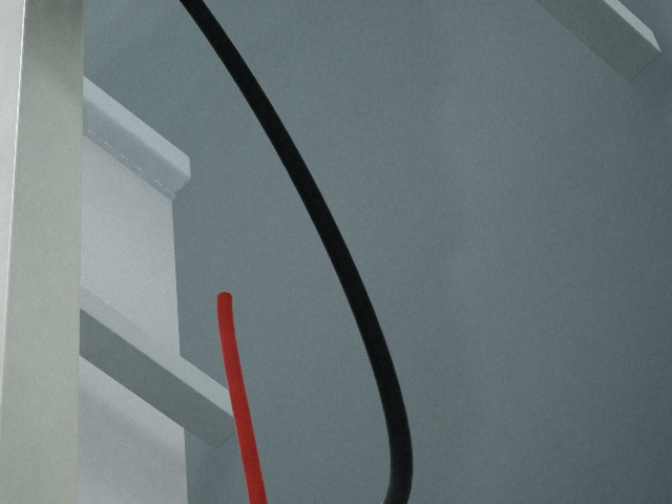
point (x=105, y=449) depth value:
2.089 meters
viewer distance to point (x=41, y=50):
0.723 meters
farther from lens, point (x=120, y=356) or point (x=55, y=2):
Point (x=120, y=356)
